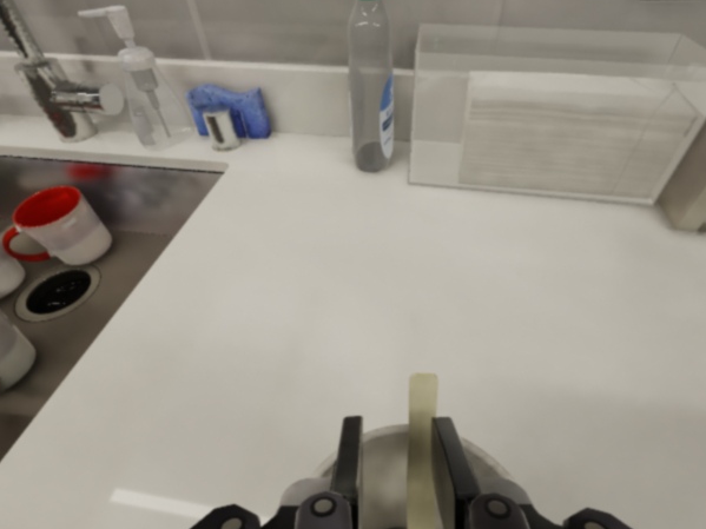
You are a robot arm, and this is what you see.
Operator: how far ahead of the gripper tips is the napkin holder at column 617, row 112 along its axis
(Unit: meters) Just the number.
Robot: 0.274
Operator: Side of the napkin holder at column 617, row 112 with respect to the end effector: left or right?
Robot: right
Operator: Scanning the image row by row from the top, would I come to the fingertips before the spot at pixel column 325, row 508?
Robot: yes
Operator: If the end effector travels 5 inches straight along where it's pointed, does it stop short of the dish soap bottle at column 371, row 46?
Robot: yes
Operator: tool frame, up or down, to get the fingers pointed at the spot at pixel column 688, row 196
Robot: up
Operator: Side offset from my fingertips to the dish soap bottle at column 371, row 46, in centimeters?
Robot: left: 1.3
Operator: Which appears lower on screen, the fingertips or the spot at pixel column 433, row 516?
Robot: the spot at pixel column 433, row 516
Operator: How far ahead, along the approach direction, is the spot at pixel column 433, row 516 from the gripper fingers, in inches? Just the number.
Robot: 0.4
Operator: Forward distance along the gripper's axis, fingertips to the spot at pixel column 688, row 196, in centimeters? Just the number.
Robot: 28.3
